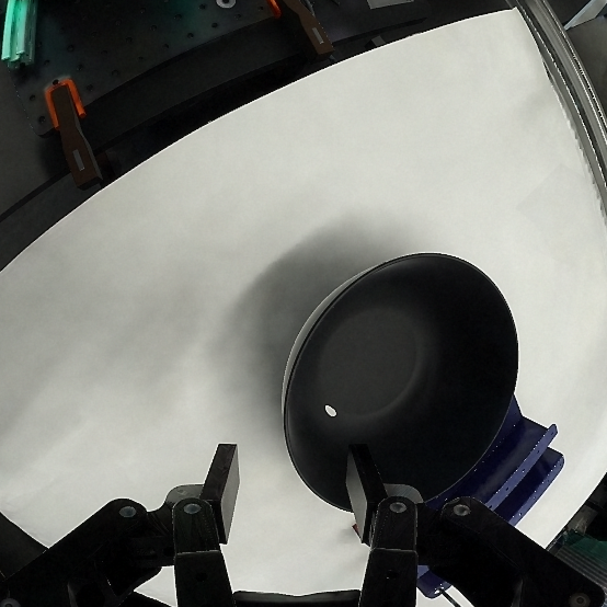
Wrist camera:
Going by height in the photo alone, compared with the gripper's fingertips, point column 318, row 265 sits higher.
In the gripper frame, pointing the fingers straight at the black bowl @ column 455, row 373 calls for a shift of 131 mm right and 13 mm down.
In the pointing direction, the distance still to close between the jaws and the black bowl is 120 mm.
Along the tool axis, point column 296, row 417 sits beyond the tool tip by 85 mm.
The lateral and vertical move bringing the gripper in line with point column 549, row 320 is 297 mm right and 3 mm up.
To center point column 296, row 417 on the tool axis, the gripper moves 3 mm right and 24 mm down.
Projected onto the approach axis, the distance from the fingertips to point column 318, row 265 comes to 113 mm.
